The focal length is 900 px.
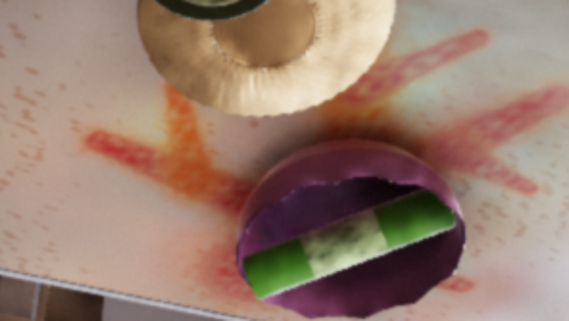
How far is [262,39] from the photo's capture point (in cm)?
19.5

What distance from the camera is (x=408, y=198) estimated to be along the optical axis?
0.28 metres

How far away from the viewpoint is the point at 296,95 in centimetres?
20.8

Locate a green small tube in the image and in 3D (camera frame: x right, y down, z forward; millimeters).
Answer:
[348, 245], at (19, 26, 278)

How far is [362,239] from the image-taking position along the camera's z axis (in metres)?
0.28

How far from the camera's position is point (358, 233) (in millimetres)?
279

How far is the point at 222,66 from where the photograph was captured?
19.9 centimetres

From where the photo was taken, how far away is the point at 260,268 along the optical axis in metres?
0.28

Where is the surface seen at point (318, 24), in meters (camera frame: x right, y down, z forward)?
(0.007, -0.029, 0.196)

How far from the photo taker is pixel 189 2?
0.15 metres
